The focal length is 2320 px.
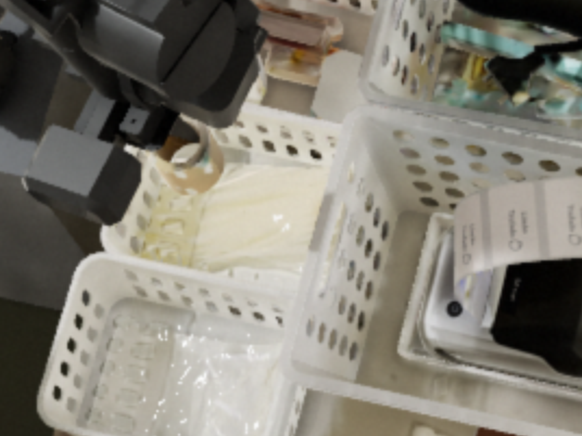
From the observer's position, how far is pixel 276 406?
4.871 ft

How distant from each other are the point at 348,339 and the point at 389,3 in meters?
0.224

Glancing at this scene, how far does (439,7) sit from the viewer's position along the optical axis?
1612 mm

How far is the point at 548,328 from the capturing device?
1496mm

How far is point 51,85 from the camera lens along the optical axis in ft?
5.473

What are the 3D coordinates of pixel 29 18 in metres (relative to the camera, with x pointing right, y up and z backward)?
(-0.133, 0.101, -1.176)

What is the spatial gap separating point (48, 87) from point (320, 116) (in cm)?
20.5

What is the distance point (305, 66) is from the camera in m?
1.625

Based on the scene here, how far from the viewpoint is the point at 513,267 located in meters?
1.514

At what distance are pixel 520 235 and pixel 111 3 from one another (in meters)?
0.359

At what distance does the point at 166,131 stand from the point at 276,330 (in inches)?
11.87

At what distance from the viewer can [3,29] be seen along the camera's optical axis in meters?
1.687

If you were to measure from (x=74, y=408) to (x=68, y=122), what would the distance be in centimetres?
24.3

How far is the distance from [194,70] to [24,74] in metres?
0.505

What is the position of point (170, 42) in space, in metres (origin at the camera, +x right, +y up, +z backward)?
(-0.061, 0.089, -1.168)

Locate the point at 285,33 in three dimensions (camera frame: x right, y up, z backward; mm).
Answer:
(-4, 129, -1614)

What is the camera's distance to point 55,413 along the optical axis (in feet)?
5.034

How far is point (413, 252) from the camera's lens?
158.6cm
